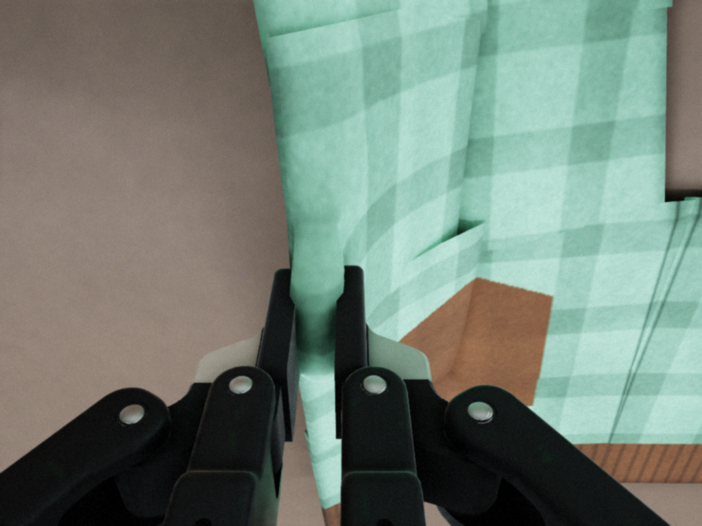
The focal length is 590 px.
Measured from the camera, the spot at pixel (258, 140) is 8.1 in away.
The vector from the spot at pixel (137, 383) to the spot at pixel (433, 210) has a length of 6.6 in.
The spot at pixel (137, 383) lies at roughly 10.8 in from the camera.
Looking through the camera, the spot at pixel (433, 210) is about 7.6 in away.
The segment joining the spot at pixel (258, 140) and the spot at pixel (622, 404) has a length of 7.9 in.
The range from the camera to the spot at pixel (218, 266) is 9.3 in.
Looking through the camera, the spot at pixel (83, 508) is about 4.2 in away.
